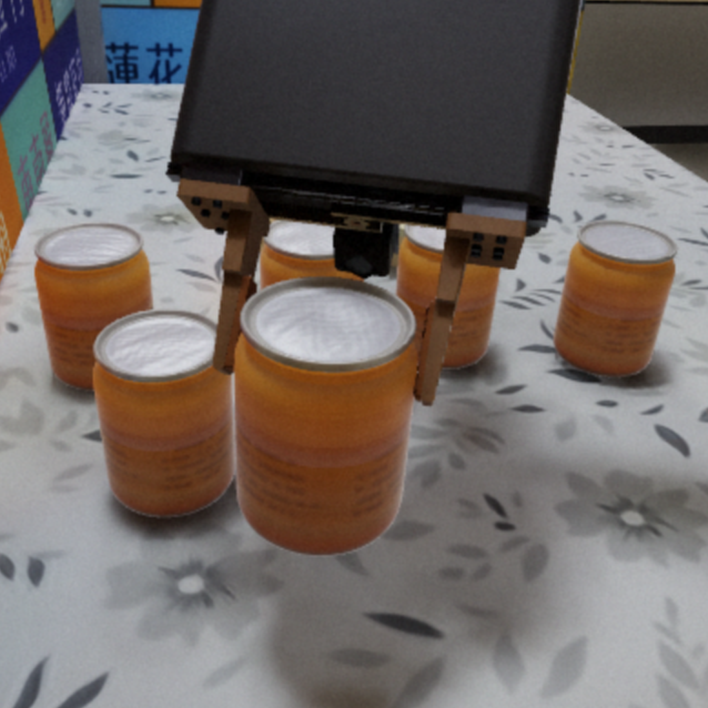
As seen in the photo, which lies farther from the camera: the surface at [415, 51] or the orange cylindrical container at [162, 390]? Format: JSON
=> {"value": "orange cylindrical container at [162, 390]"}
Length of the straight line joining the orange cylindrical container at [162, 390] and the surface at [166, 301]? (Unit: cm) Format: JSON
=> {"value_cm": 24.3}
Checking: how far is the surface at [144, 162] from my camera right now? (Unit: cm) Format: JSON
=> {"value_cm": 84.7}
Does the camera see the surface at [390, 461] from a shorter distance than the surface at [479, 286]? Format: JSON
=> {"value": true}
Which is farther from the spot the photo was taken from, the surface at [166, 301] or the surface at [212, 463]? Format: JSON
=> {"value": "surface at [166, 301]"}
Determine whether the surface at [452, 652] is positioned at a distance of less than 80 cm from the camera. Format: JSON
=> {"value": true}
